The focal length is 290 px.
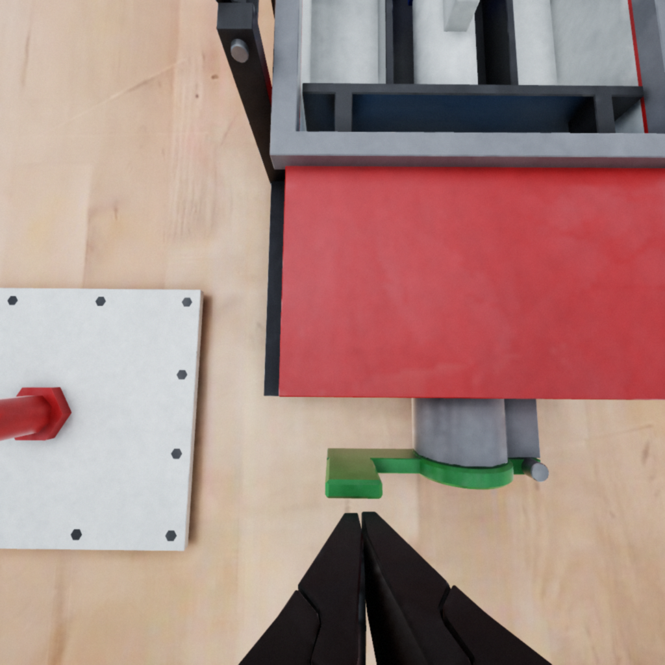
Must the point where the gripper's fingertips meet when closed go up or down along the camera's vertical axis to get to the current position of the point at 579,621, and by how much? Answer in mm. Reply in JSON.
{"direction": "down", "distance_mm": 90}

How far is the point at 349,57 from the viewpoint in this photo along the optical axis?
137 millimetres

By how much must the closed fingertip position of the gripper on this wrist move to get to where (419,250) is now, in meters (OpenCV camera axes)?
(0.020, -0.081, 0.007)

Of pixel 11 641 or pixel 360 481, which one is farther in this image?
pixel 11 641

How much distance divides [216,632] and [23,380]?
0.16m

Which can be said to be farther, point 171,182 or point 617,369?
point 171,182

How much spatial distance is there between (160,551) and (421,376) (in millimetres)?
166

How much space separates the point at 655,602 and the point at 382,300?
0.22 meters

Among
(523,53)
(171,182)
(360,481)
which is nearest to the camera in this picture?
(360,481)

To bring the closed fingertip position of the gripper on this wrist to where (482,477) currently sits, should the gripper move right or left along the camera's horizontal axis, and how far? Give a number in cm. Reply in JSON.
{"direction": "right", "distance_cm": 3.9}

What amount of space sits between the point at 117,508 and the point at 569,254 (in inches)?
8.66

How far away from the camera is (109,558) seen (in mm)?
149

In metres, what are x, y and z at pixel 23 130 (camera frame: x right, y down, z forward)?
(-0.191, -0.125, 0.177)

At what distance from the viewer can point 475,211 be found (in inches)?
3.57

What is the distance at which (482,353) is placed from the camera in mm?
86

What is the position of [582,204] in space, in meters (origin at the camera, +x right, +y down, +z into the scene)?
(0.079, -0.041, 0.091)

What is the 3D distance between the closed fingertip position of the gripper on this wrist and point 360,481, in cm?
1.5

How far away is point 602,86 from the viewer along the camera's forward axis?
96 millimetres

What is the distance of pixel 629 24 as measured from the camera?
0.10 meters

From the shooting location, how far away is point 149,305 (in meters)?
0.16

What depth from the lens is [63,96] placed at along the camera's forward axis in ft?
0.59

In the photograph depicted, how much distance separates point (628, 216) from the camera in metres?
0.09

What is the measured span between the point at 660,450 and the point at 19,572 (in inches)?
13.51

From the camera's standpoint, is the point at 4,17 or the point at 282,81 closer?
the point at 282,81

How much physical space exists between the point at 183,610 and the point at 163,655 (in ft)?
0.07

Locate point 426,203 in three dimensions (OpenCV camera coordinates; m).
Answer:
(0.030, -0.041, 0.091)

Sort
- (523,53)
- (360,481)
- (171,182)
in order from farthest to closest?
1. (171,182)
2. (523,53)
3. (360,481)
